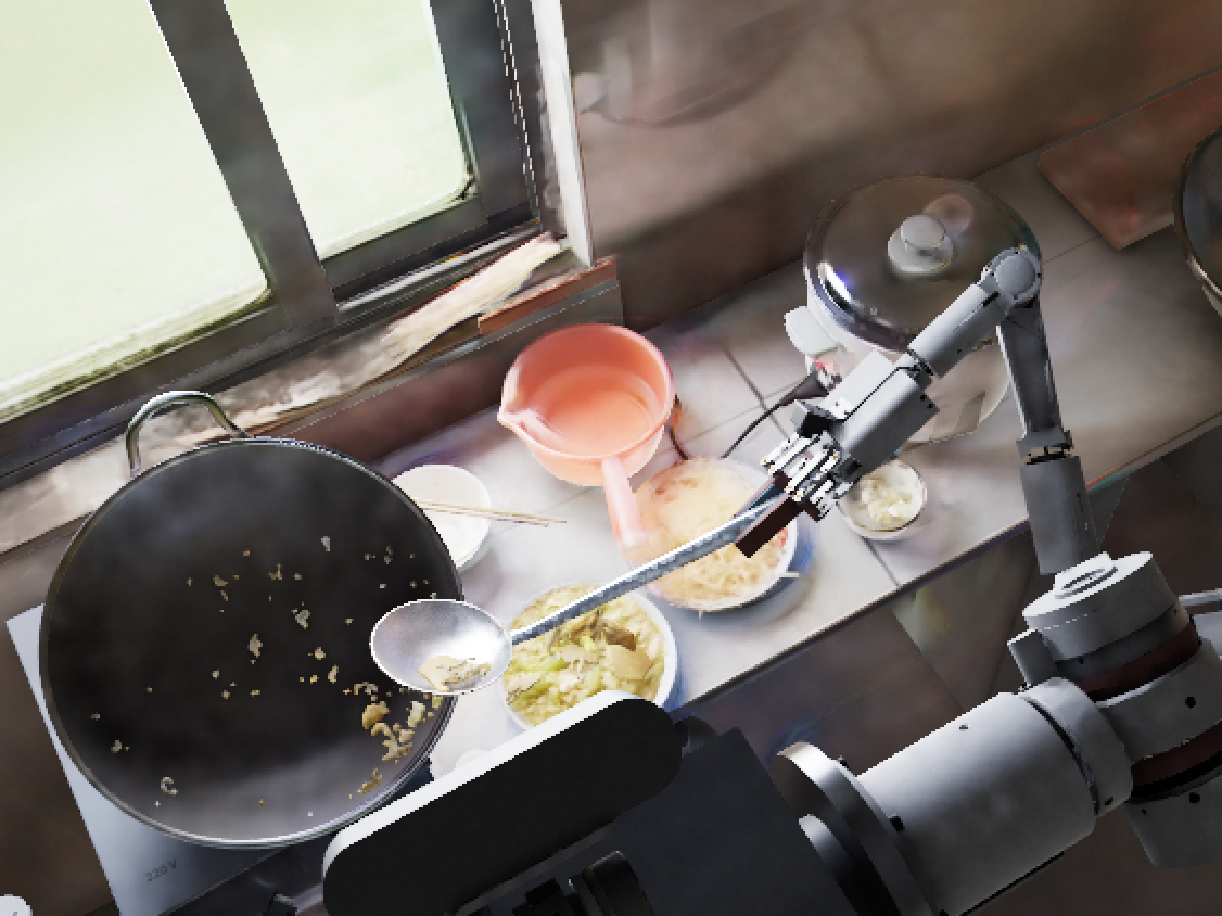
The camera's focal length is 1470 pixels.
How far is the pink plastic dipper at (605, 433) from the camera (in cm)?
161.3
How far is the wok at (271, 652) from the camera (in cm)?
125.6
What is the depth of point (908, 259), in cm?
149.8
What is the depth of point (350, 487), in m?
1.33
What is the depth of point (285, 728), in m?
1.37
